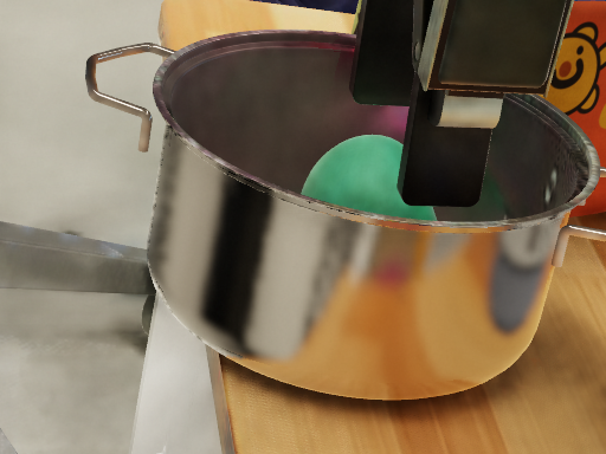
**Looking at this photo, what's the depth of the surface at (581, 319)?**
roughly 59.9 cm

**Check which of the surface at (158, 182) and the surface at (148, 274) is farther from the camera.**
the surface at (148, 274)

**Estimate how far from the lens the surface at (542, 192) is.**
roughly 57.6 cm

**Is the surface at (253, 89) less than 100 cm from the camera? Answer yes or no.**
yes

